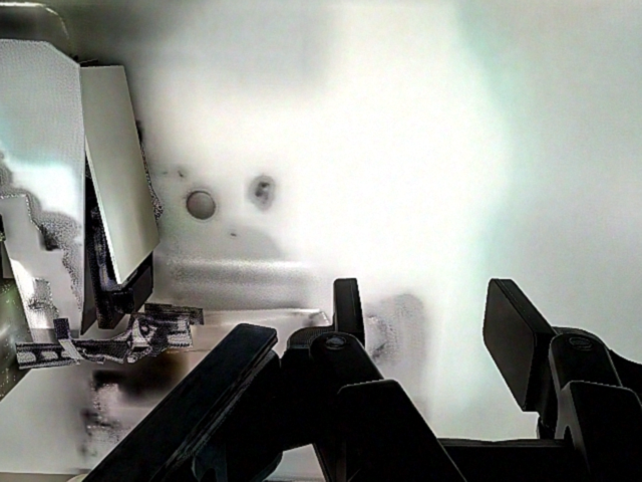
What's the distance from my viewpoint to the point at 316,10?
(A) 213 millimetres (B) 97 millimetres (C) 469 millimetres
(C) 469 millimetres
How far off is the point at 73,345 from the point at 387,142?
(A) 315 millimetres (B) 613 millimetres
(A) 315 millimetres
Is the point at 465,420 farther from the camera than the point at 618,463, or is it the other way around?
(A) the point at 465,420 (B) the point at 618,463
(A) the point at 465,420
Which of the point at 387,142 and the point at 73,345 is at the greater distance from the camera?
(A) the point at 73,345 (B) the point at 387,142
(B) the point at 387,142
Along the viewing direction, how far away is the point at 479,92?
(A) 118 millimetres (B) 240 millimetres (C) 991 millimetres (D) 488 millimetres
(D) 488 millimetres
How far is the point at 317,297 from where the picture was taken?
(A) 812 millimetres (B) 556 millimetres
(B) 556 millimetres
